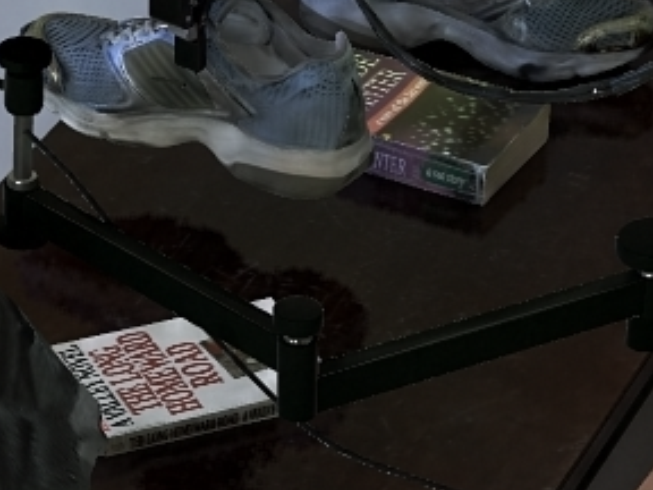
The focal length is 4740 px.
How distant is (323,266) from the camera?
3.23 metres

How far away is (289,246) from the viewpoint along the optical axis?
3252mm

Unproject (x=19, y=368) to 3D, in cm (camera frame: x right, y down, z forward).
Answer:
(-17.5, 7.0, 270.1)

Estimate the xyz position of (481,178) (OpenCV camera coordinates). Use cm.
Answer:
(10.8, -4.6, 329.7)

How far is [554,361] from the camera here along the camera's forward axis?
314.0 cm

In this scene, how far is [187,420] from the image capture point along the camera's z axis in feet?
9.97

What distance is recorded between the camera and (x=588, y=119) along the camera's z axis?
3416mm

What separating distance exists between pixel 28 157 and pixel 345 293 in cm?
51.5

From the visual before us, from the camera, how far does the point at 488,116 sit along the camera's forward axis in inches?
131.97

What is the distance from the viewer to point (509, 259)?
10.654ft

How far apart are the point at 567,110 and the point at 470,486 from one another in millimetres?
491

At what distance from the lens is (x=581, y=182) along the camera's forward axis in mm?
3339

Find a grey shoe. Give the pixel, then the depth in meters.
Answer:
(134,91), 3.225 meters

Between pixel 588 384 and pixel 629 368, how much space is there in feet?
0.11

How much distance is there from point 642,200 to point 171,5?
396 millimetres
